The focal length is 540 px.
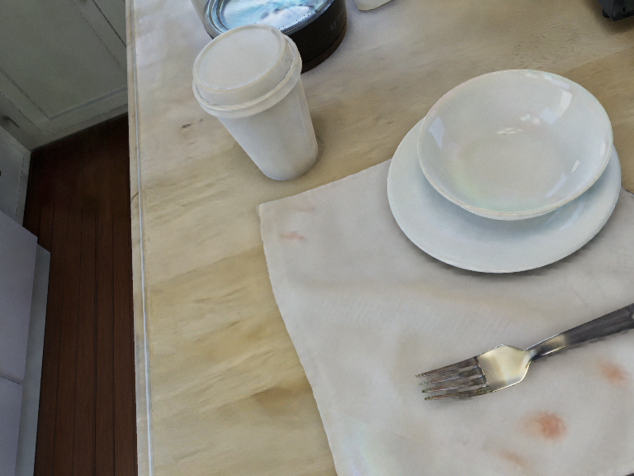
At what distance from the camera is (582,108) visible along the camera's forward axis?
39.5cm

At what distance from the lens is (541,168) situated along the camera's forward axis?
416 millimetres

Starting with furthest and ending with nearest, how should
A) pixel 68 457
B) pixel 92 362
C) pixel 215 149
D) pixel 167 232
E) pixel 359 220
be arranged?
pixel 92 362 > pixel 68 457 > pixel 215 149 > pixel 167 232 > pixel 359 220

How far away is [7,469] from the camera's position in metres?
1.331

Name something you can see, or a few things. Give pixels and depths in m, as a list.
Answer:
- white bowl [486,119]: 0.442 m

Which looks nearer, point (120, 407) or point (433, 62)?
point (433, 62)

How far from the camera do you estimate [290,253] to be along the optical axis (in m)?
0.450

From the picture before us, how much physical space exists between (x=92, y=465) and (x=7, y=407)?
26.4cm

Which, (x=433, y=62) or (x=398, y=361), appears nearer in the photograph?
(x=398, y=361)

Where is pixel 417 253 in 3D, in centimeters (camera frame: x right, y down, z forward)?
(7.8, 1.2, 41.5)

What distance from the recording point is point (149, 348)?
444mm

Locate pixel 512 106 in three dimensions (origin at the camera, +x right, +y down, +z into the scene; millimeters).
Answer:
(160, -108, 434)

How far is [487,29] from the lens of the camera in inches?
20.80

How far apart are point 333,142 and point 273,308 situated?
0.568 feet

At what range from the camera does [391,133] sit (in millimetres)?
492

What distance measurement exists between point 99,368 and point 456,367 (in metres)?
1.418

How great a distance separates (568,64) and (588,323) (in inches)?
10.08

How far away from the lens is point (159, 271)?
1.587 feet
